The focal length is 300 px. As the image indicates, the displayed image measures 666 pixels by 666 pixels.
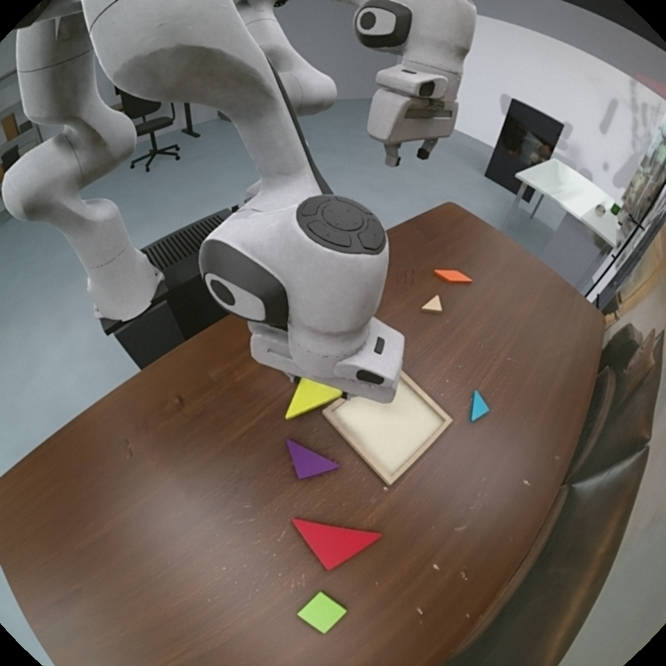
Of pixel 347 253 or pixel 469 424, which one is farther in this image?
pixel 469 424

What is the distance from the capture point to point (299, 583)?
319 mm

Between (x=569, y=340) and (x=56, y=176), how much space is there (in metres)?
1.108

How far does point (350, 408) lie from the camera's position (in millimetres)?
487

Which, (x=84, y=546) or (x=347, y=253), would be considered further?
(x=84, y=546)

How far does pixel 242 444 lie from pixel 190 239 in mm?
693

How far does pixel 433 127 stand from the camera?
37.9 centimetres

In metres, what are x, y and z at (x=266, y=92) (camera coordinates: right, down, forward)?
(-0.058, -0.211, 0.204)

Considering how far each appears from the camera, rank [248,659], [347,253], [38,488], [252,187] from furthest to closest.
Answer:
[252,187], [38,488], [248,659], [347,253]

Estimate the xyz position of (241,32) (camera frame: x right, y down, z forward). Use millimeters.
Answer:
(-68, -224, 140)

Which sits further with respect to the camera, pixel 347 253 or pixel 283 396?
pixel 283 396

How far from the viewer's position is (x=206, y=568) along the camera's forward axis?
0.314 m

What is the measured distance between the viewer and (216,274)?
0.242 meters

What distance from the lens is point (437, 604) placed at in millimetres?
303

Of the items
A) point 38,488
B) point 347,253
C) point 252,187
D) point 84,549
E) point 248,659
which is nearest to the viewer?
point 347,253

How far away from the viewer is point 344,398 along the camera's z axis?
0.441m

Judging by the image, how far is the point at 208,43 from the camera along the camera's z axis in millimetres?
124

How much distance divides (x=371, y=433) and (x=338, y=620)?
0.987 feet

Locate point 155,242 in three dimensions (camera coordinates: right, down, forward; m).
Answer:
(-0.570, -0.289, 0.835)

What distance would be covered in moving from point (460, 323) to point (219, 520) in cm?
58.8

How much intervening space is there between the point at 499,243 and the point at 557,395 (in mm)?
526

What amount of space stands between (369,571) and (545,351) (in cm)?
60.0

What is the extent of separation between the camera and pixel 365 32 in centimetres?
27.6
